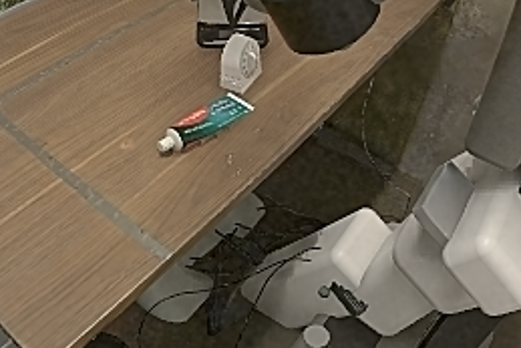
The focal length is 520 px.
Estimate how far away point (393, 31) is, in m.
1.142
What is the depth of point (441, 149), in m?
1.833
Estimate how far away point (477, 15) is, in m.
1.512
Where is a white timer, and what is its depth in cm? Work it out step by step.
Position in the image: (240, 59)
Endpoints: (241, 34), (241, 94)
Apparent span = 94 − 34 = 60 px
Actual span ≈ 10.5 cm
Distance = focal length × actual span / apparent span = 520 × 10.5 / 60 = 91.0 cm
